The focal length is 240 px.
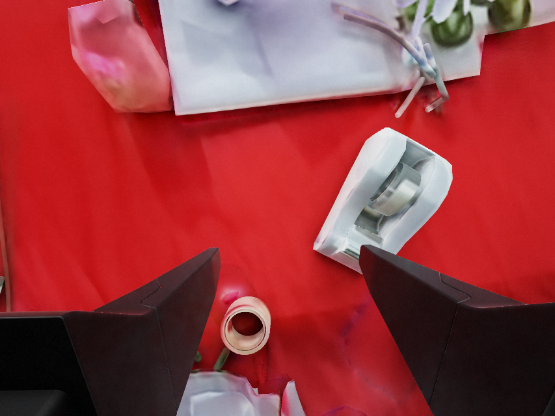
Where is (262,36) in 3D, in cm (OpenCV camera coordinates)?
(-1.2, -13.3, 18.5)

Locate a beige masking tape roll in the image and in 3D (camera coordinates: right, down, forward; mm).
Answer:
(228, 337), at (-36, 94, 172)

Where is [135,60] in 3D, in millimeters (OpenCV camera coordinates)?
(-89, -93, 146)

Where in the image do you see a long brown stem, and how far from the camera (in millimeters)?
(3, 242), 180 millimeters

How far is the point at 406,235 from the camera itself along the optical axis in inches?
6.44

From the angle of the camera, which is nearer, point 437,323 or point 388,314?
point 437,323

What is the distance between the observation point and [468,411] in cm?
5.9

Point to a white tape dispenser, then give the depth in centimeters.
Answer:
(395, 203), 15.7 centimeters

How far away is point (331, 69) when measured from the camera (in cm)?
18.7

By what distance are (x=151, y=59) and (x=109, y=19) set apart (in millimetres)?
28

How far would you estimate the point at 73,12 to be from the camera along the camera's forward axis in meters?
0.127

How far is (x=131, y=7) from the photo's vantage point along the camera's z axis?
13.5 cm

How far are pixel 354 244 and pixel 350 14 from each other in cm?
17.3

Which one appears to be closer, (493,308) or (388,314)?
(493,308)

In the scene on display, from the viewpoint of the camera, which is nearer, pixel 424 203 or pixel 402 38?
pixel 424 203

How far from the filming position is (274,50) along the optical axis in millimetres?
185

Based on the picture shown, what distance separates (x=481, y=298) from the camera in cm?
6.1

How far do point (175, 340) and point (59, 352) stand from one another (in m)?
0.035

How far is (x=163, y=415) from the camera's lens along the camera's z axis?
6.2 centimetres

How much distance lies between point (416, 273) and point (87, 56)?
199 millimetres
